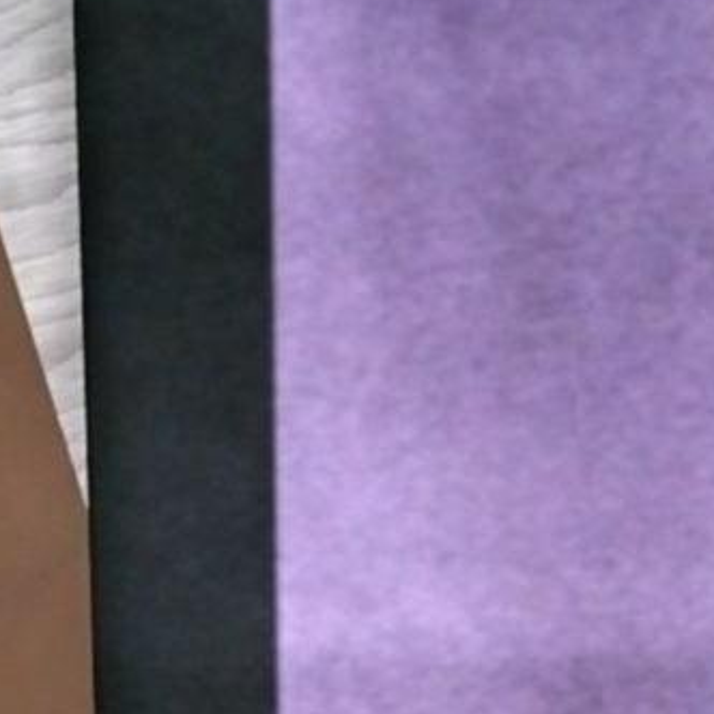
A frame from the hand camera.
[request] please estimate depth for the spot at [291, 29]
(Unit: centimeters)
[reply] 22.4 cm
[request] Estimate the distance between the camera and the spot at [263, 117]. (Unit: centimeters)
[reply] 22.5 cm
[request] i need the depth for the spot at [216, 5]
(Unit: centimeters)
[reply] 22.3 cm
[request] I'd like the distance from the camera to the spot at [259, 175]. (Unit: centimeters)
[reply] 22.6 cm
[request] Estimate the distance between the camera and the spot at [209, 390]. (Unit: centimeters)
[reply] 23.0 cm
[request] I'd like the distance from the camera to the spot at [411, 84]. (Unit: centimeters)
[reply] 22.5 cm
